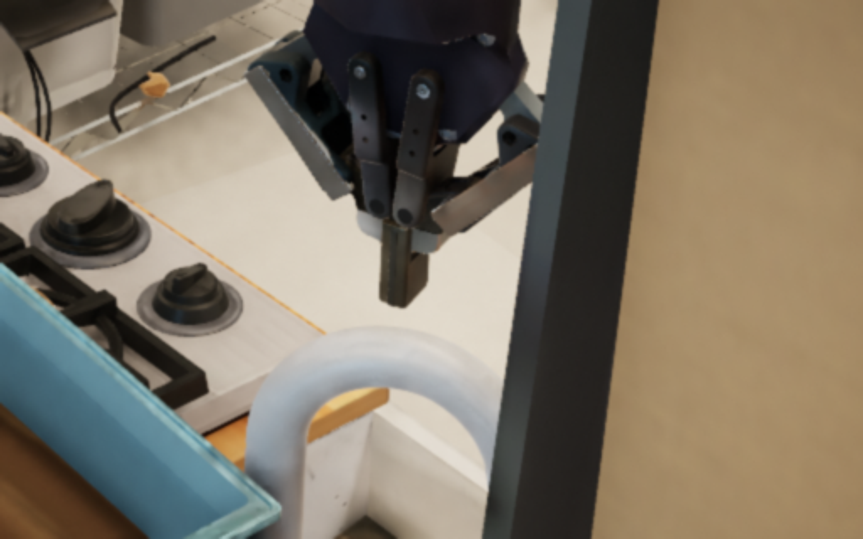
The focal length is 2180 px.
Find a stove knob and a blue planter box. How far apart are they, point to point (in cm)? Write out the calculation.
Stove knob: pixel (68, 224), depth ≈ 107.6 cm
Blue planter box: pixel (88, 389), depth ≈ 75.3 cm
Gap in the image plane ≈ 8.8 cm
Depth gap = 107.6 - 75.3 = 32.3 cm
Straight-line distance = sqrt(gap in the image plane^2 + depth gap^2) = sqrt(8.8^2 + 32.3^2) = 33.5 cm
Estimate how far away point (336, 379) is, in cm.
69.4
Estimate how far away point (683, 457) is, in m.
0.502
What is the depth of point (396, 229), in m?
0.812
